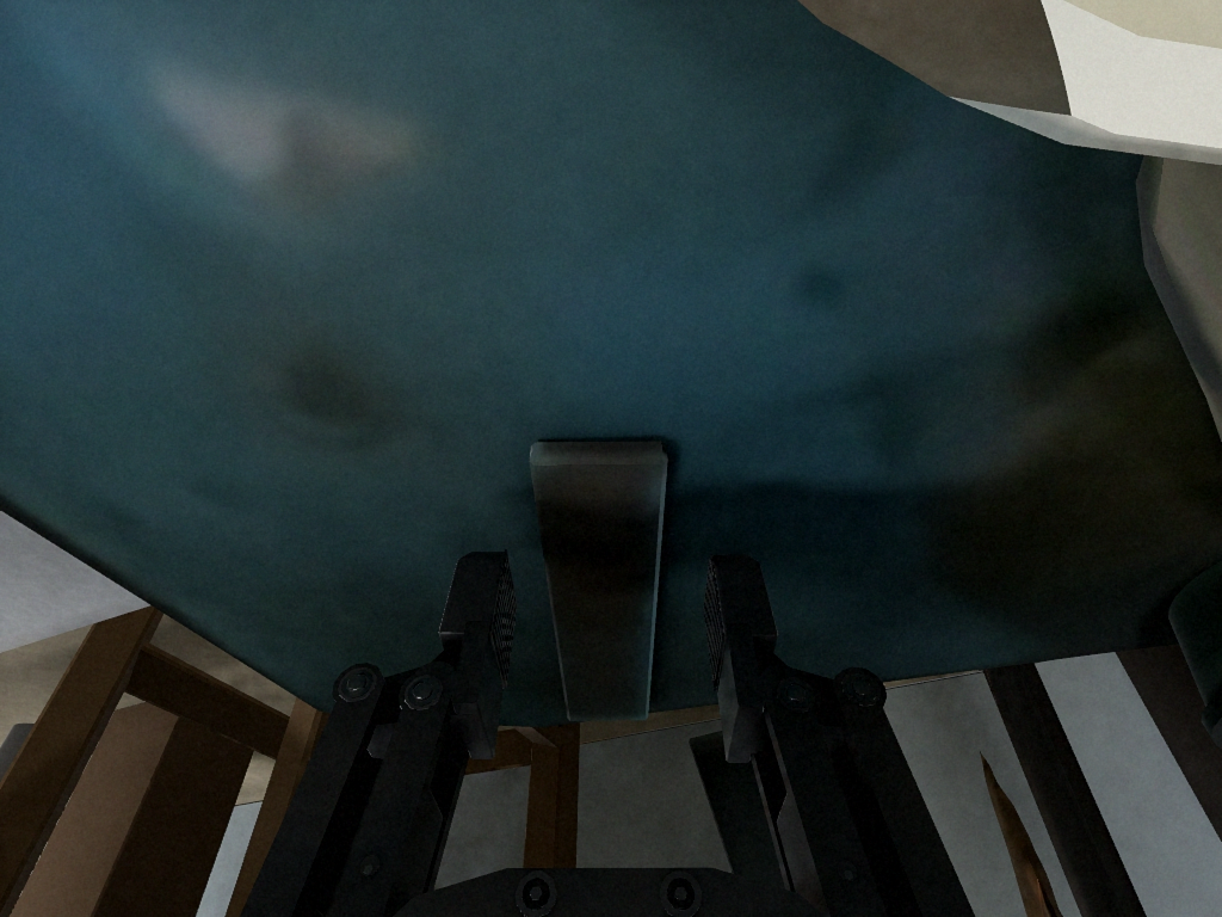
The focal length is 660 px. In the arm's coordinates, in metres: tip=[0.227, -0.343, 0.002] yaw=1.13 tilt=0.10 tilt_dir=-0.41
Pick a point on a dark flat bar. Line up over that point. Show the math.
Dark flat bar: at (597, 554)
Spot straight below the gripper: (609, 518)
Gap right in the picture ≈ -0.003 m
Gap up in the picture ≈ -0.012 m
Picture right, in the arm's axes = (cos(yaw), sin(yaw)) = (cos(1.13), sin(1.13)) = (0.427, 0.904)
Picture up, in the arm's axes = (-sin(yaw), cos(yaw)) = (-0.904, 0.427)
Move = gap right · picture right + gap up · picture up = -0.003 · (0.427, 0.904) + (-0.012) · (-0.904, 0.427) = (0.010, -0.008) m
Goal = tip + move = (0.227, -0.343) + (0.010, -0.008) = (0.237, -0.351) m
Length of the move = √(0.010² + (-0.008)²) = 0.013 m
Lined up before moving (within 0.02 m)? 0.013 < 0.02, so yes
